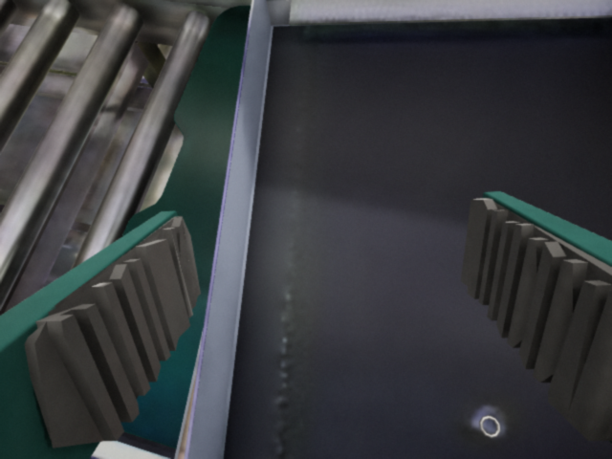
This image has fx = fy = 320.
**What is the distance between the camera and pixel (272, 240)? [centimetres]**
19.5 cm

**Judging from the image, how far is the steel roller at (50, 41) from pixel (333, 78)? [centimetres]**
47.2 cm

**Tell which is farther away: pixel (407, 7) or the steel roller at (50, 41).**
the steel roller at (50, 41)

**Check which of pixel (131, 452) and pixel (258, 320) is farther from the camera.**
pixel (131, 452)

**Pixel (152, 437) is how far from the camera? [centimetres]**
25.9 cm

